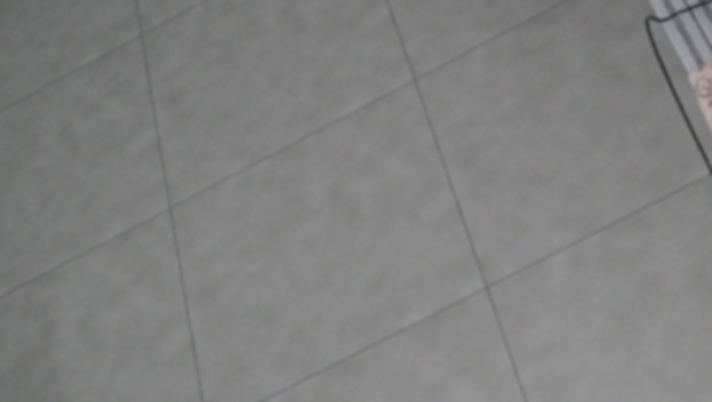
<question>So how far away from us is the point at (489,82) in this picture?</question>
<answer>11.1 feet.</answer>
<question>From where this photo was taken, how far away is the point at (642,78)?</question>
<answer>10.4 feet.</answer>
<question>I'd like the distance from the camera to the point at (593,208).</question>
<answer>10.0 feet.</answer>
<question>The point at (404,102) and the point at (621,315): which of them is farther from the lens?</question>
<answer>The point at (404,102).</answer>
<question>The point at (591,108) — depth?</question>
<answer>10.5 feet.</answer>
